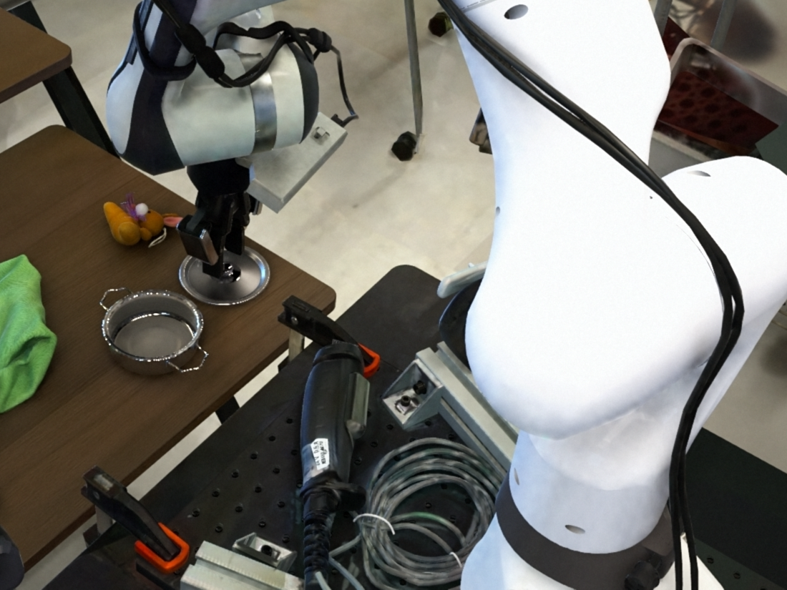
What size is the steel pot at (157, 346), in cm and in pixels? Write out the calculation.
Real size ~ 9.8 cm
Edge pixels: (103, 334), (203, 325)
Size in the image = sqrt((203 - 103)**2 + (334 - 325)**2) = 100 px
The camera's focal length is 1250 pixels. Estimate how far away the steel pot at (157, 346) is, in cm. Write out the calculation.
Depth = focal length * real size / size in the image = 1250 * 9.8 / 100 = 122.5 cm
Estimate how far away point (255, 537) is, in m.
1.021
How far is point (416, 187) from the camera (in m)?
2.636
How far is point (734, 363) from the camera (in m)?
0.773
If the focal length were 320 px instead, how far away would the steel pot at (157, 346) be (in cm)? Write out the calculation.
Depth = focal length * real size / size in the image = 320 * 9.8 / 100 = 31.4 cm
